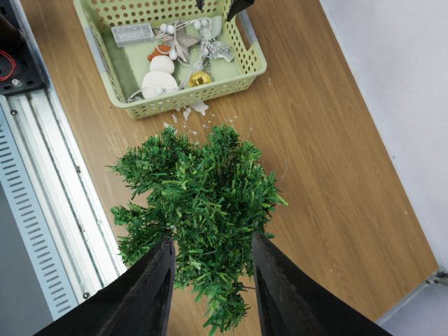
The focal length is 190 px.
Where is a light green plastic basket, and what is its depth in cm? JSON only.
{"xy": [232, 75], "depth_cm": 45.3}
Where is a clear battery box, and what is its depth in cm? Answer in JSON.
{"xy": [129, 33], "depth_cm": 39.2}
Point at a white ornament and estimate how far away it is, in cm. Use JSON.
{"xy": [164, 75], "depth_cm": 38.2}
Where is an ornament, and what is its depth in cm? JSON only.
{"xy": [213, 32], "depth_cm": 44.3}
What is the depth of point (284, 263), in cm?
6.5
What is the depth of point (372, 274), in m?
0.478
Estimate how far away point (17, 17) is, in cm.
35.7
